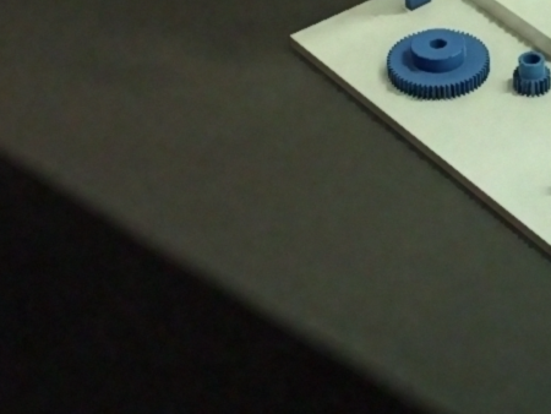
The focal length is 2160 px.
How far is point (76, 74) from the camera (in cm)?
135.7
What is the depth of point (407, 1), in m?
1.381
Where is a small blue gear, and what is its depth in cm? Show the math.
Position in the image: (530, 81)
Edge pixels: (532, 51), (532, 96)
Apparent size = 96 - 51 = 45 px
Actual size ≈ 2.7 cm
Depth = focal length * actual size / apparent size = 2160 * 2.7 / 45 = 129.6 cm
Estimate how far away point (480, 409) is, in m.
1.083
